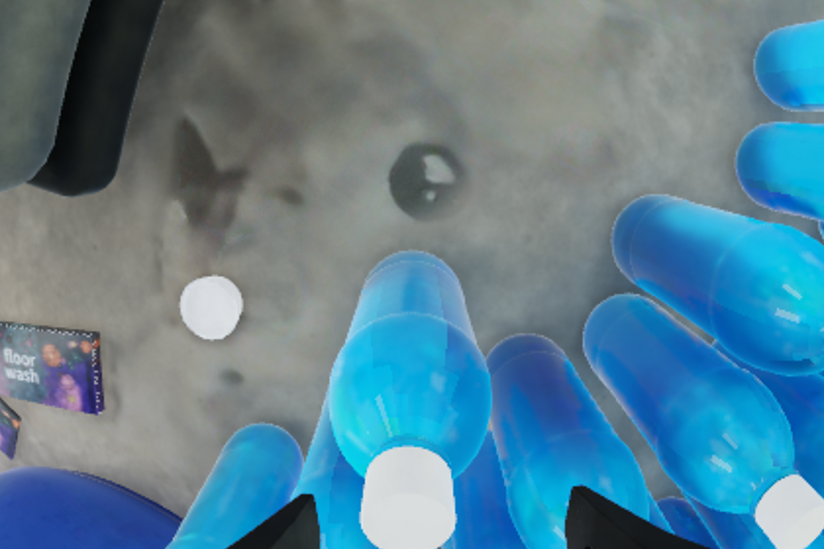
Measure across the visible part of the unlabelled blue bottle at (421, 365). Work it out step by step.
Physical size ≈ 6.8 cm
Opposite edges: (334, 365), (486, 365)
Size in pixels = 486 - 334 = 152 px
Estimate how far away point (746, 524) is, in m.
0.298
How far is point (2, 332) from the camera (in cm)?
40.4
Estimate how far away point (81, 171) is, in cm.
27.2
